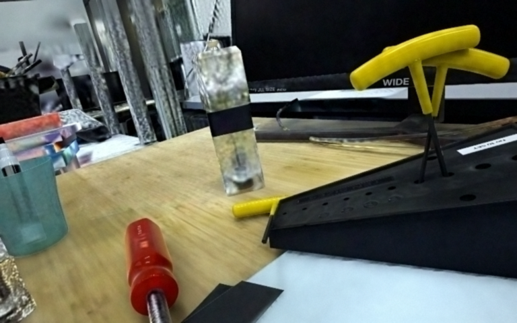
* **the tall rectangular block seen at column 225, row 98 span across:** 1.8 inches.
* **the tall rectangular block seen at column 225, row 98 depth estimate:** 13.3 inches.
* **distance from the red screwdriver seen at column 147, row 276 to the yellow wrench seen at column 462, row 35:** 9.4 inches.
